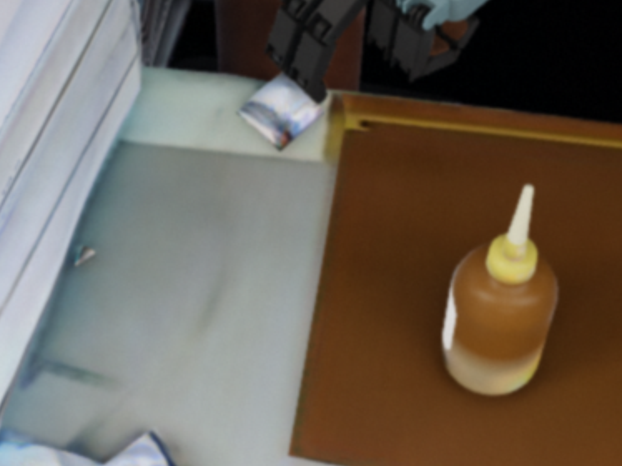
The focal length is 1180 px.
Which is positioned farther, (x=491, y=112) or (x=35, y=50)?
(x=491, y=112)

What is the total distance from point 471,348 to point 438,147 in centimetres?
23.3

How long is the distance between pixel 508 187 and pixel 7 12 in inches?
15.87

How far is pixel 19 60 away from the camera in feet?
2.382

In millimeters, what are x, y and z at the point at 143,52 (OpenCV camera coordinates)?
(-155, -167, 1100)

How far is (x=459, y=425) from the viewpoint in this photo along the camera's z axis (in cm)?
79.8

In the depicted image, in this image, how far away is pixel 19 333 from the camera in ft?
2.505

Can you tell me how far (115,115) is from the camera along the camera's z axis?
2.942 feet

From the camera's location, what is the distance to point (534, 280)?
2.425 ft

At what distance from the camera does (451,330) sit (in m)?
0.781

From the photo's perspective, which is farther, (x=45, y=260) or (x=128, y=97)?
(x=128, y=97)

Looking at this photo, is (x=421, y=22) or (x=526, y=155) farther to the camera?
(x=526, y=155)

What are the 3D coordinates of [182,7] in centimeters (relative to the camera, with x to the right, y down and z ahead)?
(-13.4, -23.5, 123.7)

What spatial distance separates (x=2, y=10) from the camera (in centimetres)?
75.1

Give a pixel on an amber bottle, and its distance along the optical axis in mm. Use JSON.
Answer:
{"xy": [493, 358], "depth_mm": 768}

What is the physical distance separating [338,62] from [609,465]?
57.4 centimetres

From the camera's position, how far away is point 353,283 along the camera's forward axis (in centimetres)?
86.8

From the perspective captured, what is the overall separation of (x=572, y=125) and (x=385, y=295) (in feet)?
0.775
